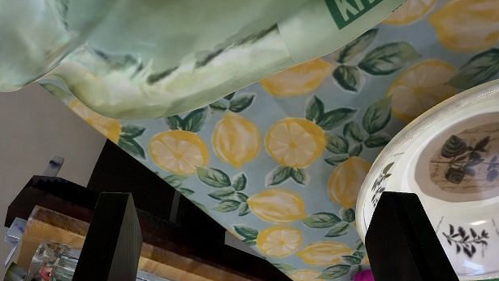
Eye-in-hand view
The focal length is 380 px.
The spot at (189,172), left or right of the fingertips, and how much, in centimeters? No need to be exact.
Seen from the wrist camera, the spot at (189,172) is offset from the fingertips by 6 centimeters left.

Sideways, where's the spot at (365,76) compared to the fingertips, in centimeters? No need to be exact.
Compared with the fingertips, the spot at (365,76) sits off to the side by 14 centimeters right.

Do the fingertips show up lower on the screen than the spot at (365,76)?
Yes.

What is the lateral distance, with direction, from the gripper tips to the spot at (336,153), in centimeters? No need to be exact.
To be in line with the spot at (336,153), the fingertips should slide 13 centimeters right.

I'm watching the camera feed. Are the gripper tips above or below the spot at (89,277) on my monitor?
In the 2D image, the gripper tips are above the spot at (89,277).

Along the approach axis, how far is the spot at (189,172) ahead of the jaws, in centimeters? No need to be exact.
For the fingertips to be even with the spot at (189,172), the arm must advance 30 centimeters.

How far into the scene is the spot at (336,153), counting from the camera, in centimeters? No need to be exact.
From where the picture was taken, the spot at (336,153) is about 49 centimeters away.

